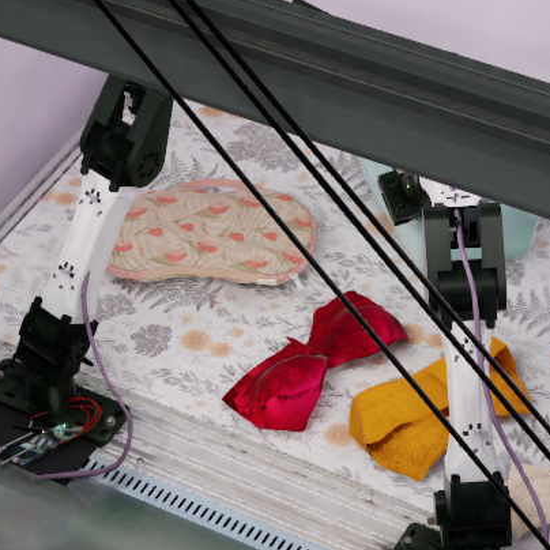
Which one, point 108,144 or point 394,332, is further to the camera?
point 394,332

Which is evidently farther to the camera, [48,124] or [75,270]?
[48,124]

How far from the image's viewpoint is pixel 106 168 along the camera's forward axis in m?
2.64

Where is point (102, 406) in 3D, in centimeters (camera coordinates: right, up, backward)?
(-22.6, -17.2, -277.1)

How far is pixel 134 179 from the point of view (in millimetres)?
2612

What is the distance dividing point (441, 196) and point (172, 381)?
54.3 centimetres

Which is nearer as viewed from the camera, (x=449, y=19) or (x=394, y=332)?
(x=394, y=332)

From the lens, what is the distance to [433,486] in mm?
2669

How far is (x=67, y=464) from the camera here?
106.81 inches

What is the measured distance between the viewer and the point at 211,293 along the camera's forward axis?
2.93 metres

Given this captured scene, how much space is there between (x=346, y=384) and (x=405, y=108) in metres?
1.11

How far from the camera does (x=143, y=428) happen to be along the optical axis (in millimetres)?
2755

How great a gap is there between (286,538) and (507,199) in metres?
0.98

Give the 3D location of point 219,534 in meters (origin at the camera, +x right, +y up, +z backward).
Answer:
(-0.068, -0.322, -2.624)

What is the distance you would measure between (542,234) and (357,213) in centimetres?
26.7

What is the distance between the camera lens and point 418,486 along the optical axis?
2.67 m

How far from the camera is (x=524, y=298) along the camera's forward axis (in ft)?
9.52
